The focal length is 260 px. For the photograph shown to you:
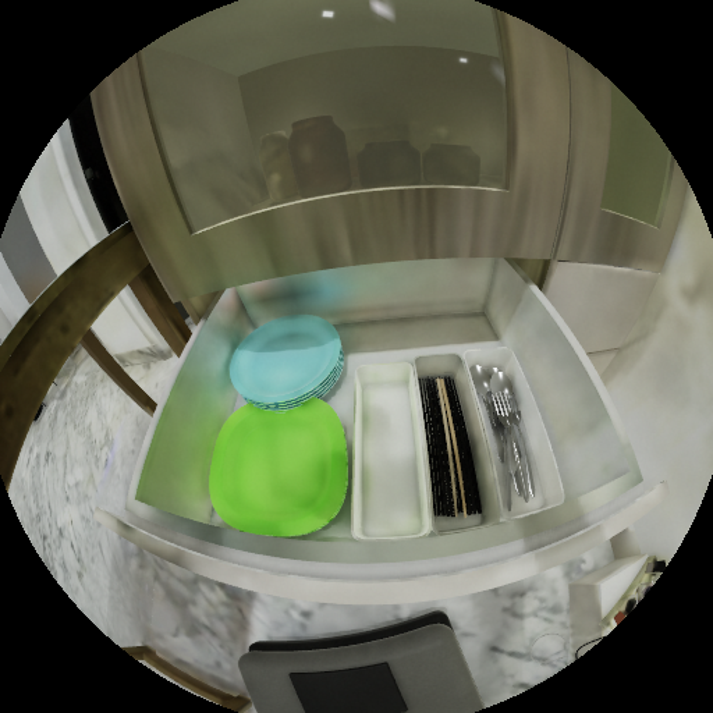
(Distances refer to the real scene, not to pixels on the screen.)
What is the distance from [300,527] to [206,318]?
0.362 metres

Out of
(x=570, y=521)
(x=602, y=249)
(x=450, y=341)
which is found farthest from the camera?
(x=450, y=341)

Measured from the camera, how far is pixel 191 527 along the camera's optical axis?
0.170m

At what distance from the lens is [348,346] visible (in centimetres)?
52.3

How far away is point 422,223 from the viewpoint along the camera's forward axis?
0.274 meters

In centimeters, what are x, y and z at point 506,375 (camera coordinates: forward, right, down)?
(39.6, 25.9, 3.3)

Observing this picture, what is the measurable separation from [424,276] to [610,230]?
0.371m

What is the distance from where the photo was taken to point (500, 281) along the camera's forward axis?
1.432 feet

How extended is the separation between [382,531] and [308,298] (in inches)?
17.43

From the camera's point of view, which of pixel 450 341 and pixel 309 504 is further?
pixel 450 341

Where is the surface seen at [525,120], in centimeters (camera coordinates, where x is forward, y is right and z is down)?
(15.7, 19.1, -26.6)

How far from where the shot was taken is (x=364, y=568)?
147 mm

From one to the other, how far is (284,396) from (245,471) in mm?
139

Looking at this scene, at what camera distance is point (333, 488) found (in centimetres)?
30.6

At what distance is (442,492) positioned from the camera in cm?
30.3

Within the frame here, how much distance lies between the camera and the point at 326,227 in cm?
28.0

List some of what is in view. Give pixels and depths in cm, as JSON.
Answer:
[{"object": "white tray", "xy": [378, 428], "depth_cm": 39.1}]

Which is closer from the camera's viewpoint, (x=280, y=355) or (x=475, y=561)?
(x=475, y=561)
